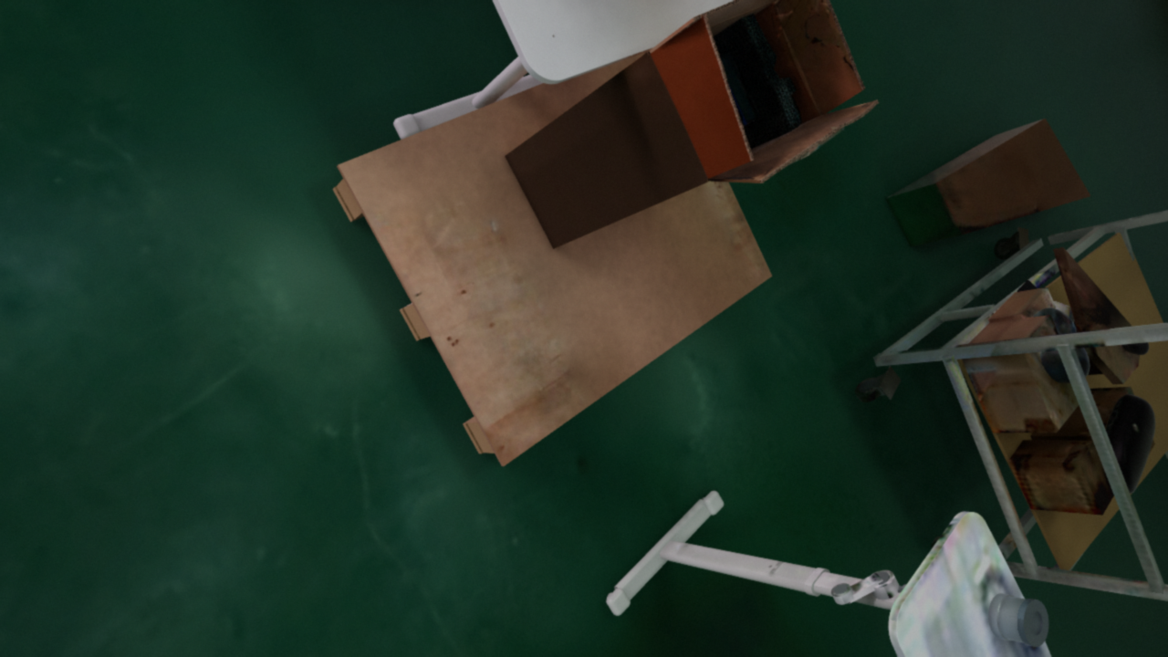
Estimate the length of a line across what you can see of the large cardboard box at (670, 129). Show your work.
Real span ≈ 81.5 cm
Edge pixels: (529, 204), (844, 39)
Span in pixels = √((844 - 529)² + (204 - 39)²) = 356 px
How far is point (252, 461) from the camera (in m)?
1.721
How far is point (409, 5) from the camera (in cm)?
204.9
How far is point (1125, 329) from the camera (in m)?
1.882
